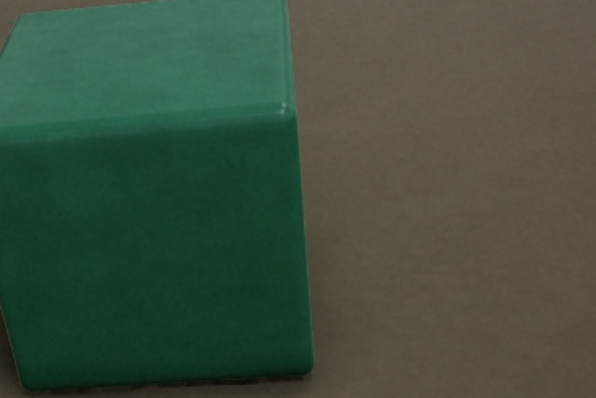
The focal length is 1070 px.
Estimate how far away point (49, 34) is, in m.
0.18
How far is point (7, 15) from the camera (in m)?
0.34
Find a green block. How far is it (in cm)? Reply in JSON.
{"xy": [197, 242], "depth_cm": 16.2}
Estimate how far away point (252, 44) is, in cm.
17.1
